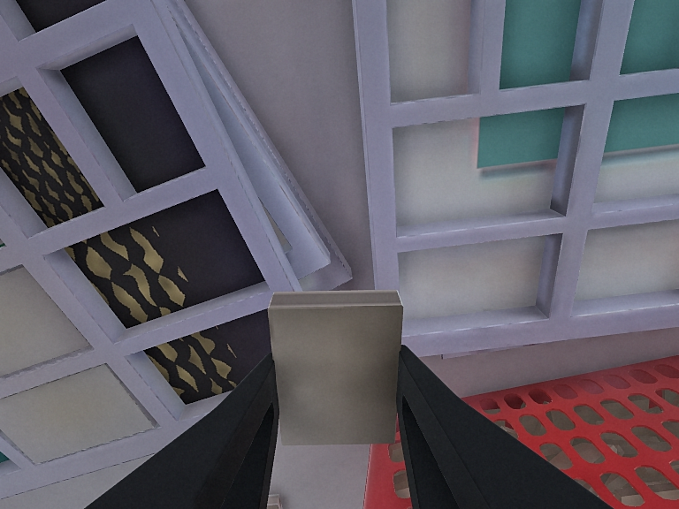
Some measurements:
Q: In this image, which is closer: the beige tile at (350, 386) or the red basket at (565, 394)?
A. the red basket
B. the beige tile
A: B.
Q: Pick the nearer of point (100, 34) and point (649, 374).
A. point (100, 34)
B. point (649, 374)
A: A.
Q: Report the depth value at point (658, 414).
A. 10 centimeters
B. 22 centimeters
C. 5 centimeters
A: B.
Q: Where along the depth axis is point (547, 67), counting from the camera?
A. 50 centimeters
B. 17 centimeters
C. 10 centimeters
D. 29 centimeters
A: B.
Q: Which one's further back, point (247, 215) or point (132, 362)?
A. point (247, 215)
B. point (132, 362)
A: B.
Q: Estimate the real-world distance between the red basket at (565, 394) and the beige tile at (350, 386).
A. 10 centimeters
B. 16 centimeters
C. 6 centimeters
D. 25 centimeters
A: D.
Q: Give an estimate of the distance between point (258, 304) and point (100, 34).
A. 1 centimeter
B. 13 centimeters
C. 6 centimeters
D. 3 centimeters
A: B.
